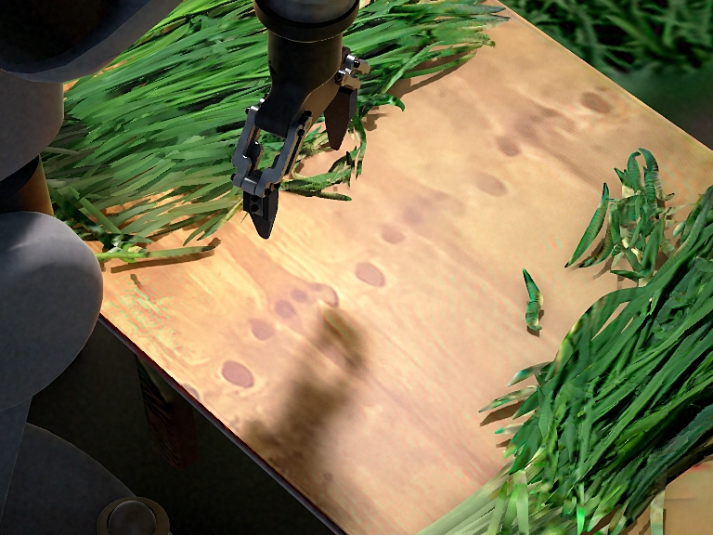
Q1. Which is farther from the spot the photo was taken from, point <239, 470> or point <19, 9>?
A1. point <239, 470>

Q2. How much is the distance from point <49, 6> to point <239, 470>? Give it in millimeters. Just the number.
A2. 1277

Q3. Is point <120, 125> farther from the camera than point <135, 27>, or is it the other way around?
A3. point <120, 125>

Q4. Under 500 mm from the camera, point <49, 6>? True or false?
A4. False.

Q5. Point <697, 311> or point <2, 40>, farther from camera?
A5. point <697, 311>

